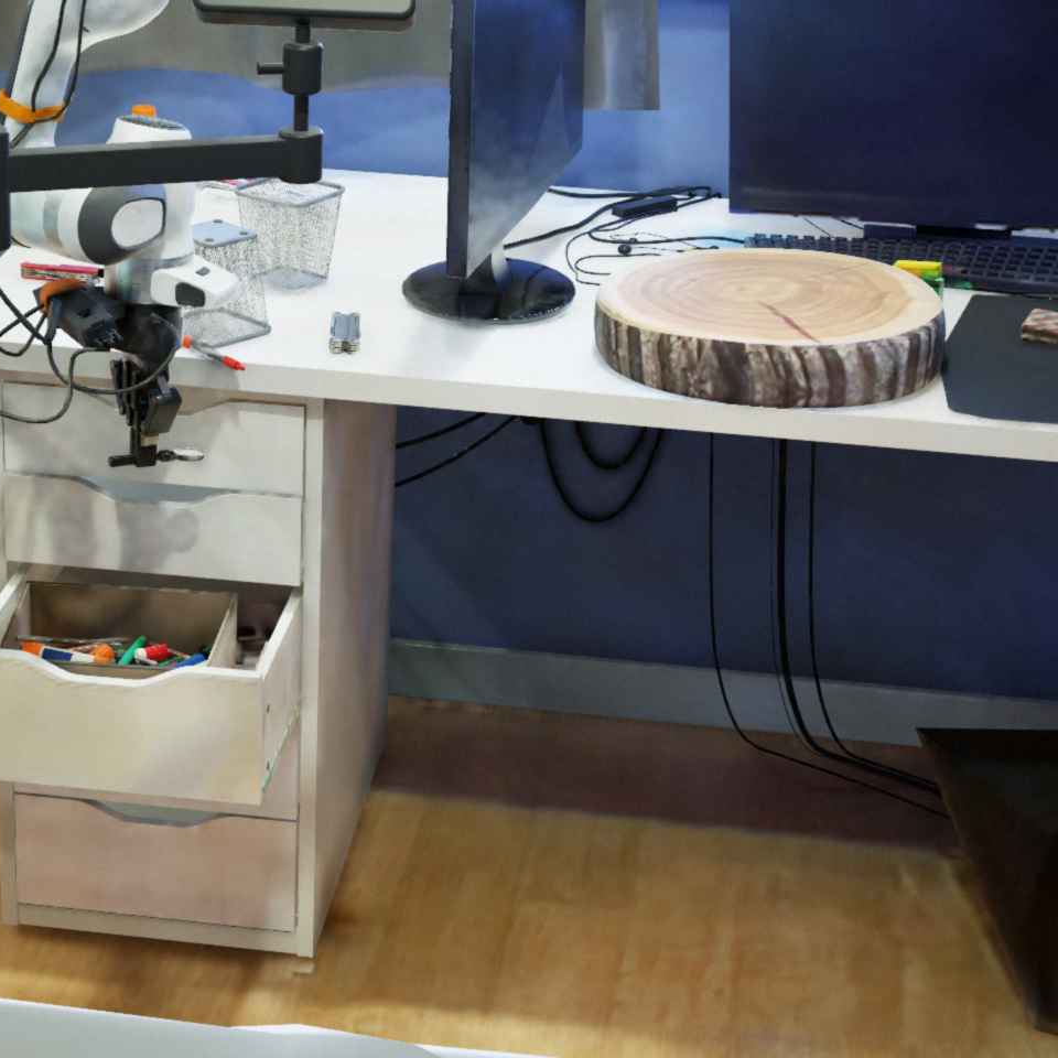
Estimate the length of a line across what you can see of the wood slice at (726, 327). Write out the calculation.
Physical span ≈ 35.9 cm
Opposite edges: (594, 327), (945, 327)
Apparent span = 945 − 594 = 351 px
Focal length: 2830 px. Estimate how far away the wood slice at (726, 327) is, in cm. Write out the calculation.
Depth = focal length × physical span / apparent span = 2830 × 35.9 / 351 = 289.5 cm
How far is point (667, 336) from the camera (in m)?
2.851
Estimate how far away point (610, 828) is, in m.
3.550
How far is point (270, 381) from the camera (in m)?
2.927
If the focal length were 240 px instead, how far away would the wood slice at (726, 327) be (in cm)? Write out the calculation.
Depth = focal length × physical span / apparent span = 240 × 35.9 / 351 = 24.5 cm
